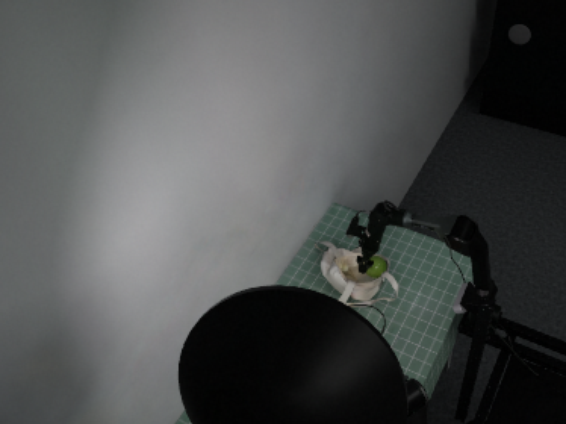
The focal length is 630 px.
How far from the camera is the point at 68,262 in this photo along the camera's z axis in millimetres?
1290

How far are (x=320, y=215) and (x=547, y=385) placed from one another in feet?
3.273

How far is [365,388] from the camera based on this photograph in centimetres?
88.7

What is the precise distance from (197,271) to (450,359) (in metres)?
1.444

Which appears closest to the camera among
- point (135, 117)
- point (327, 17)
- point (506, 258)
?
point (135, 117)

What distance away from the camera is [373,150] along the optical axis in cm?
276.4

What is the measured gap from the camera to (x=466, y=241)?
1.755 metres

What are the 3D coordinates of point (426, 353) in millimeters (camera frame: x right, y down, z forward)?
(458, 453, 2008)

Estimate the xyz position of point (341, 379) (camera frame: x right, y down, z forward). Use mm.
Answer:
(81, 231, 875)

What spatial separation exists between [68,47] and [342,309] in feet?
2.167

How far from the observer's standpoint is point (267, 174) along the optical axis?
1.933 metres

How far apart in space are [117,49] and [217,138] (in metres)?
0.454

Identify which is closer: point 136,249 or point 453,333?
point 136,249

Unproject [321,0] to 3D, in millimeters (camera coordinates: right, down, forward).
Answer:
(117, -640, 1874)

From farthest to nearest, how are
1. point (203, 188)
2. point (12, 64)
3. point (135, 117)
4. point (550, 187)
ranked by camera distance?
1. point (550, 187)
2. point (203, 188)
3. point (135, 117)
4. point (12, 64)

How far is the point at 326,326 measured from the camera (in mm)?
890

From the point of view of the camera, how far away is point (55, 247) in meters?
1.242

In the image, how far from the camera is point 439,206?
11.277ft

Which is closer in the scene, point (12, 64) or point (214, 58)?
point (12, 64)

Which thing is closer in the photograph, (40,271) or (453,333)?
(40,271)

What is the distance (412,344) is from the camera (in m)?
2.035

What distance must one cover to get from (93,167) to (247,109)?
1.831ft

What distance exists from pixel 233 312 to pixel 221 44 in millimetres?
795
